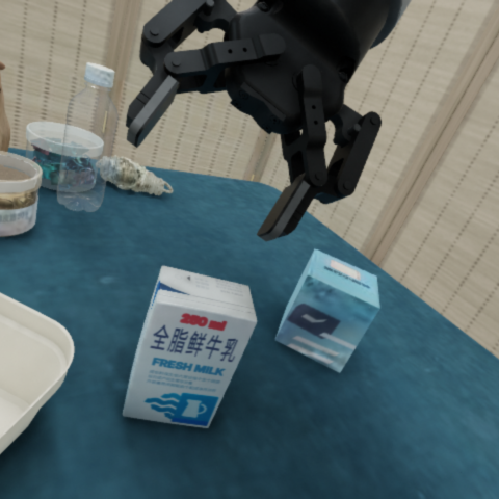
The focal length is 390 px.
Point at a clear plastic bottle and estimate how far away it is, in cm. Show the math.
Location: (102, 119)
Edges: (79, 210), (97, 85)
Size in the image = sqrt((97 - 79)^2 + (210 - 85)^2) = 126 px
Actual size: about 15.4 cm
Depth = focal length * actual size / size in the image = 390 * 15.4 / 126 = 47.7 cm
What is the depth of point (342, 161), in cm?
24.4
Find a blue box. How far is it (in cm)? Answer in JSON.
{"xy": [330, 288], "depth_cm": 36.1}
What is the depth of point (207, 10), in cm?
22.0
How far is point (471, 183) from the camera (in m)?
0.813
